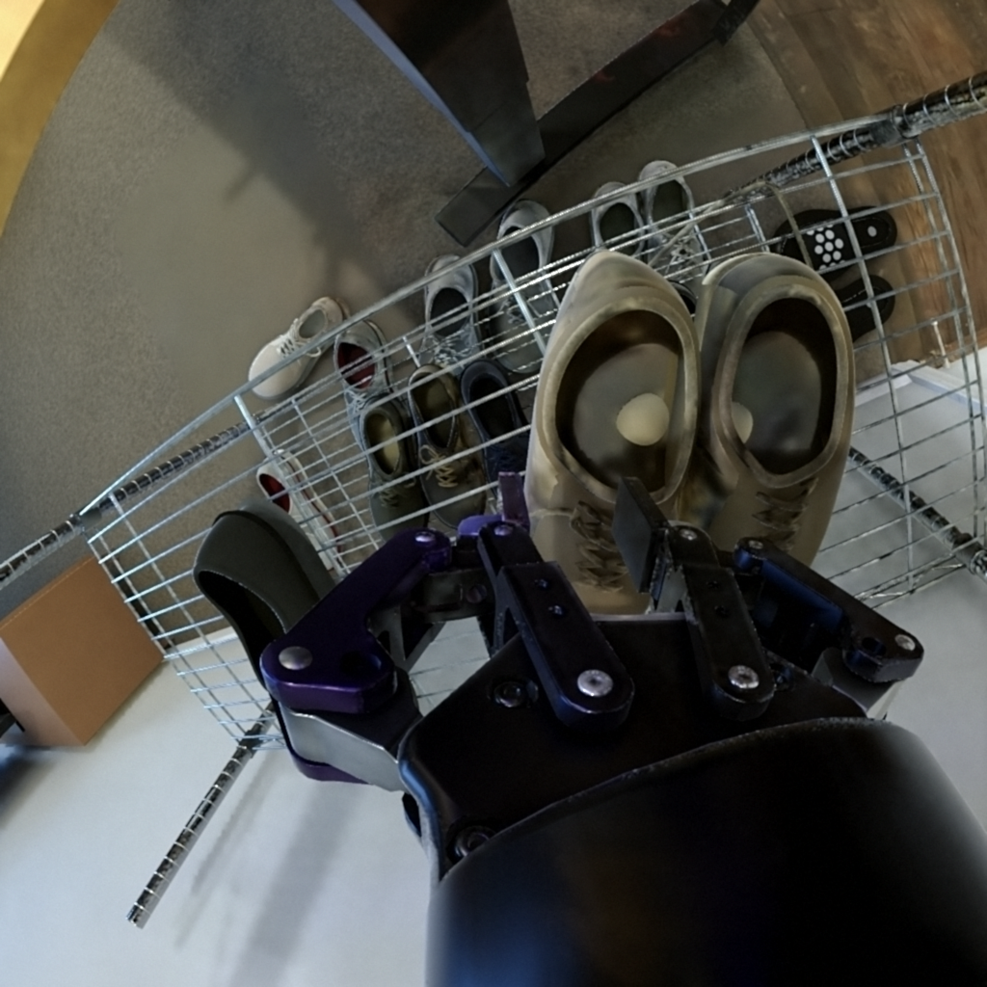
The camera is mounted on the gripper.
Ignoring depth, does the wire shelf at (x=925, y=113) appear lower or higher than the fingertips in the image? Higher
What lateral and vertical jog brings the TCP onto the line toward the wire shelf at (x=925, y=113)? 9.9 in right, 8.8 in up
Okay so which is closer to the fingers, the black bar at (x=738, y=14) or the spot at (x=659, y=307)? The spot at (x=659, y=307)
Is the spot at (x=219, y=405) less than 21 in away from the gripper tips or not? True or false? True
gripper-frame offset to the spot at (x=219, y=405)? 9.8 in left, 0.6 in down, 9.2 in forward
